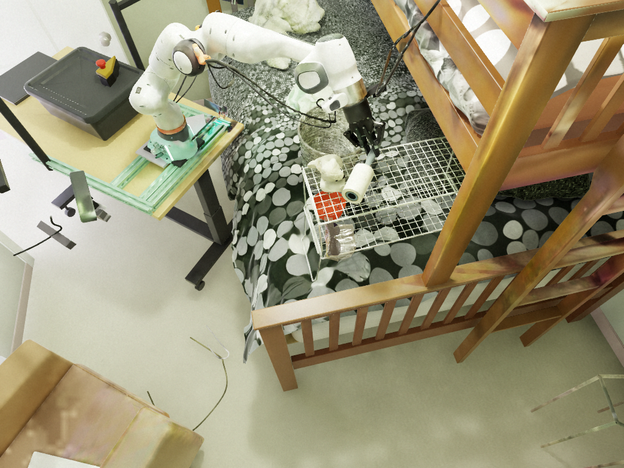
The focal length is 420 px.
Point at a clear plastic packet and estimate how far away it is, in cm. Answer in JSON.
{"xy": [344, 248], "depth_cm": 140.0}
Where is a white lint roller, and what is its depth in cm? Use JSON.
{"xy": [359, 179], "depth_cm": 117.0}
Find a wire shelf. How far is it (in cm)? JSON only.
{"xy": [313, 203], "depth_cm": 128.2}
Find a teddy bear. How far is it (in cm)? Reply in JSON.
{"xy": [332, 178], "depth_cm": 124.2}
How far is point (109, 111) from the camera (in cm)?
177.8
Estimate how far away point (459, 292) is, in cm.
161.6
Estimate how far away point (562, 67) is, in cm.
68.8
